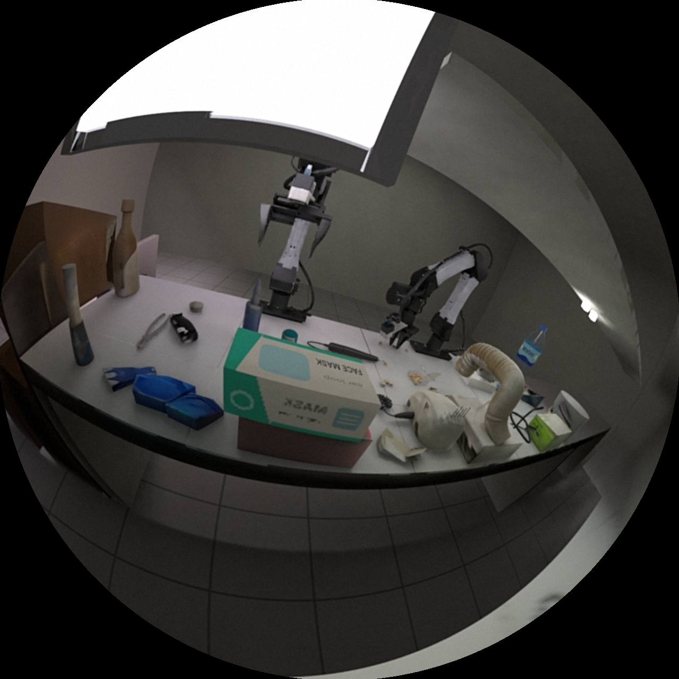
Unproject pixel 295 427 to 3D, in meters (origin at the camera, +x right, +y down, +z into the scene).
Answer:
(-0.057, 0.114, 0.288)

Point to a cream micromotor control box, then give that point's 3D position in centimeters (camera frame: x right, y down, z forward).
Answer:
(435, 426), at (19.4, 17.5, 42.6)

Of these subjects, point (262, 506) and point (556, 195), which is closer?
point (556, 195)

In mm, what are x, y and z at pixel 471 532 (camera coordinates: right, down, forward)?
(772, 1132, 891)

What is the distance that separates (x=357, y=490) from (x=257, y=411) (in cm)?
106.0

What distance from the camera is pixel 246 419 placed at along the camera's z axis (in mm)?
280

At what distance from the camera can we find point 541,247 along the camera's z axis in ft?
1.407

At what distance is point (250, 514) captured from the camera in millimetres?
763

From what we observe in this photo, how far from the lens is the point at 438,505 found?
3.452 feet

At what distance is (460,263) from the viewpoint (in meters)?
0.697

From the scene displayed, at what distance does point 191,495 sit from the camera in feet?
2.355

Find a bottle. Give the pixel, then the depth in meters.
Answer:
(127, 256), 0.455 meters

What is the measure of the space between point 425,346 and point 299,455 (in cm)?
72.4

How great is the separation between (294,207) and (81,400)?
0.548 meters

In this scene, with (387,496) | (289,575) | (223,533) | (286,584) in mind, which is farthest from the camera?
(387,496)

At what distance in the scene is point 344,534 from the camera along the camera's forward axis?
2.663ft

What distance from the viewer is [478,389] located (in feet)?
2.539

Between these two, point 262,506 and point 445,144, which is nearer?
point 445,144

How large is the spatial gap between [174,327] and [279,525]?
89.2 centimetres
